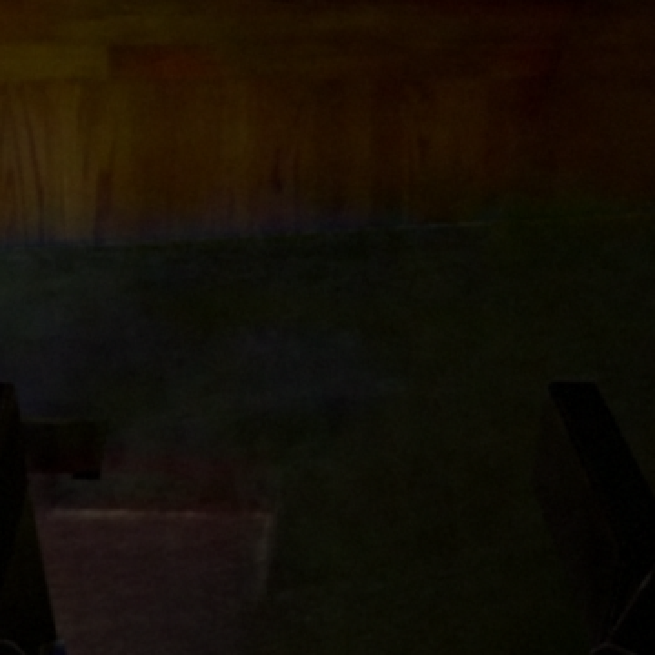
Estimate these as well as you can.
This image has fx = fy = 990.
camera-to-spot at <610, 543> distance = 13 cm
the spot at <10, 463> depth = 15 cm
the spot at <24, 466> range from camera = 16 cm
farther from camera (the spot at <570, 517> vs the spot at <62, 463>) = the spot at <62, 463>
